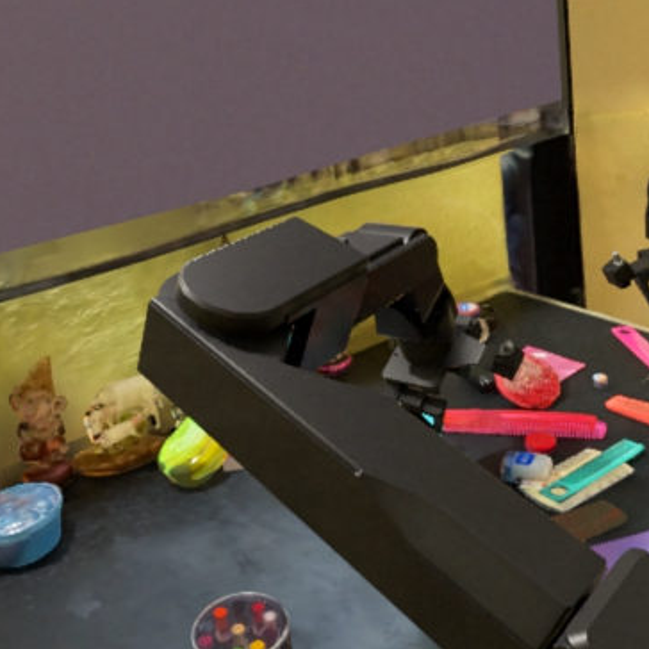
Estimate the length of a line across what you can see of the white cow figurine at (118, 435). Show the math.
True size ≈ 10.8 cm
Opposite edges: (102, 387), (129, 468)
Size in the image = √((129 − 102)² + (468 − 387)²) = 85 px
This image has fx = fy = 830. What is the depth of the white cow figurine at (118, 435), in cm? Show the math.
Depth = focal length × true size / size in the image = 830 × 10.8 / 85 = 105.5 cm
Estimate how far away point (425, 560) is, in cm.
45.7
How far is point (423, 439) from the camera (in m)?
0.514
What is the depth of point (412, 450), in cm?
50.3
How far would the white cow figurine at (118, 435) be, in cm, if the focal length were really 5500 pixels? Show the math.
Depth = focal length × true size / size in the image = 5500 × 10.8 / 85 = 698.8 cm
